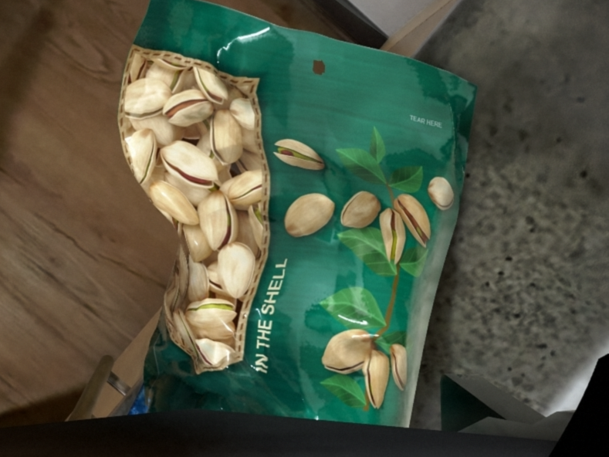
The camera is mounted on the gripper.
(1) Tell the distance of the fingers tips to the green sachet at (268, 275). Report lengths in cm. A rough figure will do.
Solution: 9 cm.
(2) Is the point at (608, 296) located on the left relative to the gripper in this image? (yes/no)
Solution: No.
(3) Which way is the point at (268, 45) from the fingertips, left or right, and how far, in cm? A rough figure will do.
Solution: Right by 2 cm.
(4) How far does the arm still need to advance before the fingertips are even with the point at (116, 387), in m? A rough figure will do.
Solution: 0.43 m.
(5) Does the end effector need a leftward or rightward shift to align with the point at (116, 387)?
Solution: Left.
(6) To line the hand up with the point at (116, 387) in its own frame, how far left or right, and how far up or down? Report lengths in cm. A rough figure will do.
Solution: Left by 8 cm, down by 9 cm.
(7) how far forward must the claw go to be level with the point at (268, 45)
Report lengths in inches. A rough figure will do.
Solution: 4 in.
